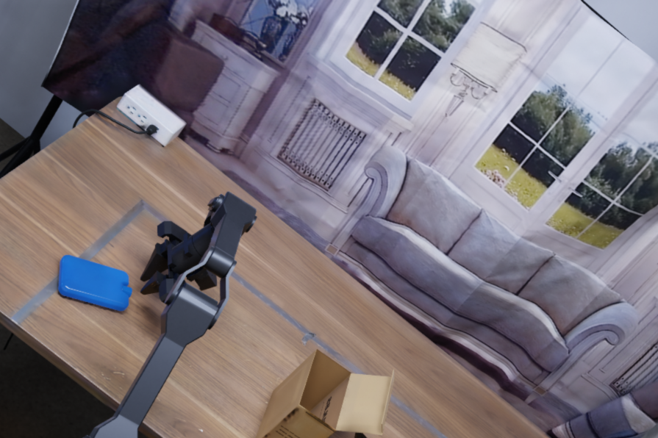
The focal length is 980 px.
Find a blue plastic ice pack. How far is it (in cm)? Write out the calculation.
Location: (108, 281)
Opposite edges: (59, 273), (131, 293)
Size in the image = √((131 − 59)² + (293 − 273)²) = 75 px
Actual size ≈ 13.8 cm
Depth = focal length × actual size / size in the image = 980 × 13.8 / 75 = 180.3 cm
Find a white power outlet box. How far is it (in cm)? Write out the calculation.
Location: (148, 111)
Opposite edges: (125, 94), (176, 136)
Size in the image = √((176 − 125)² + (136 − 94)²) = 66 px
Actual size ≈ 14.7 cm
Depth = focal length × actual size / size in the image = 980 × 14.7 / 66 = 218.3 cm
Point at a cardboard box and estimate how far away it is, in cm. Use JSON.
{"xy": [340, 396], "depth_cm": 183.5}
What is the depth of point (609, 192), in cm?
200.4
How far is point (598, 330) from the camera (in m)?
2.21
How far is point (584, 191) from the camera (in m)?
2.02
